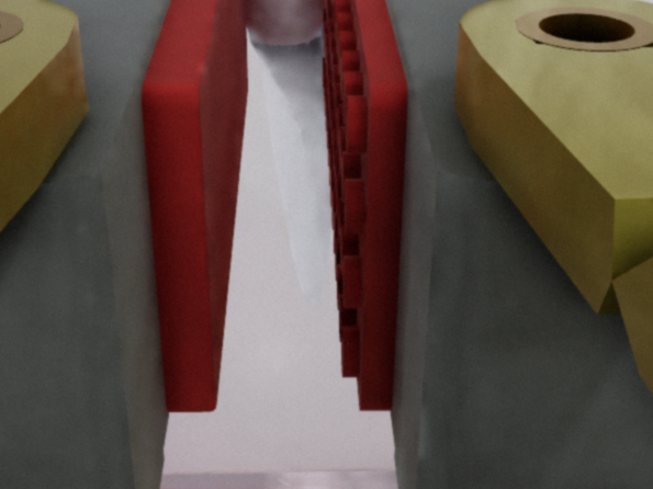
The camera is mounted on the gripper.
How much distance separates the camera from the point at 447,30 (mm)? 61 millimeters
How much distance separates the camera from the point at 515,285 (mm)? 46 millimeters
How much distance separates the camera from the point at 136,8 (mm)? 64 millimeters
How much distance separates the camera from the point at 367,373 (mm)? 64 millimeters
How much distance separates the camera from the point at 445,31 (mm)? 61 millimeters
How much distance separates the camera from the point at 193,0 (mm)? 69 millimeters
